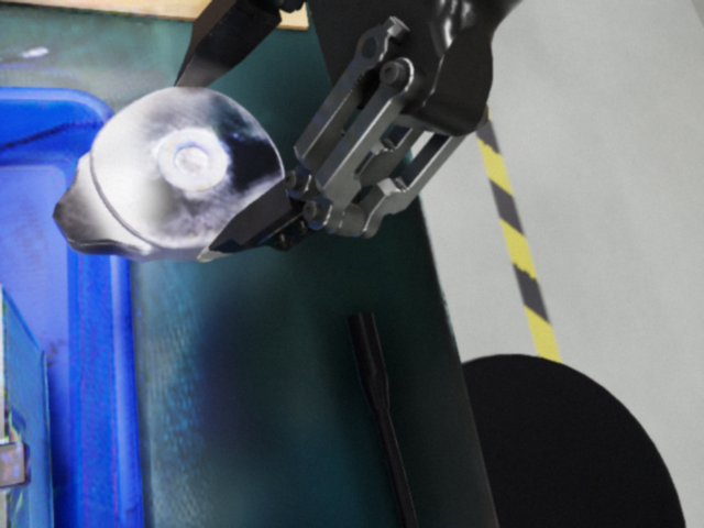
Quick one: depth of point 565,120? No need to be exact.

1.5 m

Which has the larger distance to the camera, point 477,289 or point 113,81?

point 477,289

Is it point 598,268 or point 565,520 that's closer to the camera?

point 565,520

